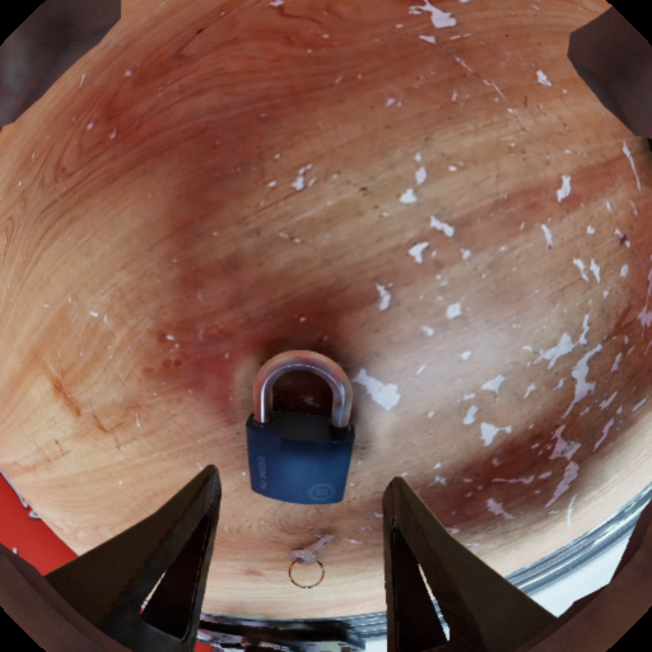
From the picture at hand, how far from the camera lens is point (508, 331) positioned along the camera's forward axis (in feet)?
0.30

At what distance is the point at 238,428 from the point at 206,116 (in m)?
0.12

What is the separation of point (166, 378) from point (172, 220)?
6.1 centimetres

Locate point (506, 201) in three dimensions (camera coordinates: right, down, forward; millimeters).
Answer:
(58, -40, 78)

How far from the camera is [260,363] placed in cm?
10.0

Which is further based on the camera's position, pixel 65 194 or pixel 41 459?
pixel 41 459

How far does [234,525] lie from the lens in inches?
5.21

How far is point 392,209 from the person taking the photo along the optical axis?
82 mm

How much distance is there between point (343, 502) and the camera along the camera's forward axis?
4.71 inches

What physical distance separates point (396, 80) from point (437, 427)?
4.83 inches

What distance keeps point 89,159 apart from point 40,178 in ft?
0.13

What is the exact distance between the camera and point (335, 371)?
8.7 cm

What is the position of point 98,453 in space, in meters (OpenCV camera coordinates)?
(-0.134, 0.075, 0.127)

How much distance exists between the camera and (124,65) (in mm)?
66

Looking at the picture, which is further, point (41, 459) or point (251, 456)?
point (41, 459)

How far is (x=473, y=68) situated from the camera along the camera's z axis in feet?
0.21

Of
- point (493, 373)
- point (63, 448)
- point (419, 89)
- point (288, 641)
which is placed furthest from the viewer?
point (288, 641)
